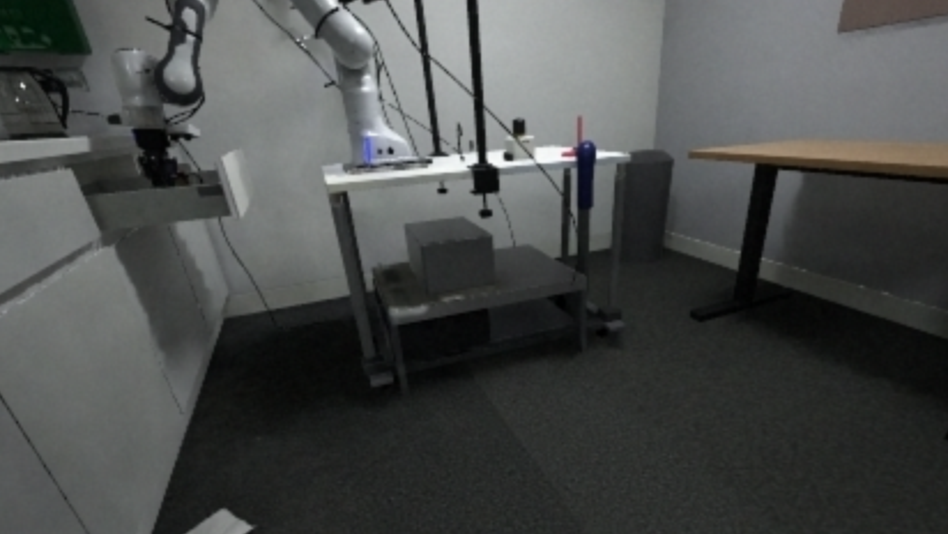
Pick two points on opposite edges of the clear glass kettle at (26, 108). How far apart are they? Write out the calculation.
True size ≈ 23.0 cm
Opposite edges: (26, 67), (26, 132)
Size in pixels = 132 − 67 = 65 px
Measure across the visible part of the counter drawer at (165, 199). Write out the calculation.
True size ≈ 46.8 cm
Opposite edges: (92, 215), (250, 181)
Size in pixels = √((250 − 92)² + (215 − 181)²) = 162 px
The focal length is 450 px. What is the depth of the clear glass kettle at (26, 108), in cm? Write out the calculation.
Distance from the camera = focal length × true size ÷ size in pixels = 450 × 23.0 ÷ 65 = 159.2 cm
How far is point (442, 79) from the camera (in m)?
2.397
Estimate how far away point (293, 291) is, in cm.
247.5
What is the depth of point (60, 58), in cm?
179.8
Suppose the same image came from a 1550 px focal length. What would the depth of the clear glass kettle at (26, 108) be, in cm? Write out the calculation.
Distance from the camera = focal length × true size ÷ size in pixels = 1550 × 23.0 ÷ 65 = 548.5 cm
